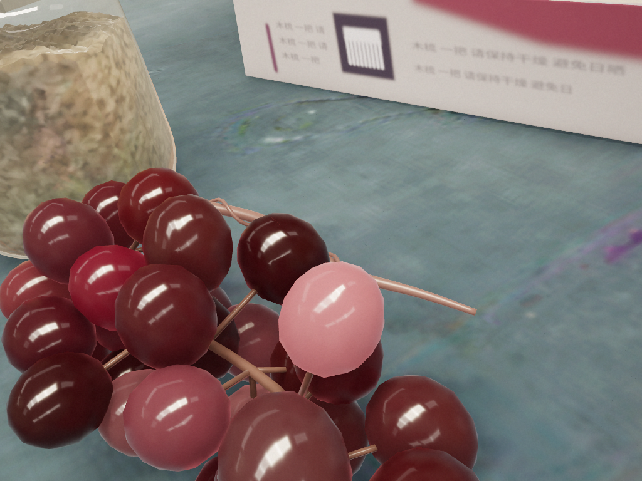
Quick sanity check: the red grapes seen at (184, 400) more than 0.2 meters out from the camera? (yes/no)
no

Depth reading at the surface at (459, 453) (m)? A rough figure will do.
The camera sees the surface at (459, 453) at a depth of 0.10 meters.

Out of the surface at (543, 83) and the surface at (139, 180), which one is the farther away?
Depth comparison of the surface at (543, 83) and the surface at (139, 180): the farther is the surface at (543, 83).

